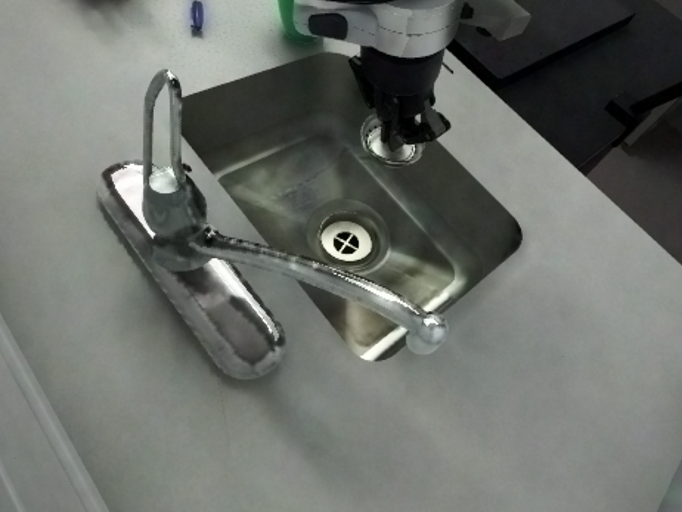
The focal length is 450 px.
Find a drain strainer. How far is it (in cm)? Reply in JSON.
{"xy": [387, 158], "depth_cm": 52.4}
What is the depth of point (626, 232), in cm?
58.9
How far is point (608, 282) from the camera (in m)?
0.535
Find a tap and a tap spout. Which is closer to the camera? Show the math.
Tap: pixel (163, 205), depth ~ 32.6 cm
Tap spout: pixel (402, 310), depth ~ 29.1 cm
Compare the depths: 29.1 < 32.6
Closer to the camera: tap spout
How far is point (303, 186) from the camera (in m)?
0.671
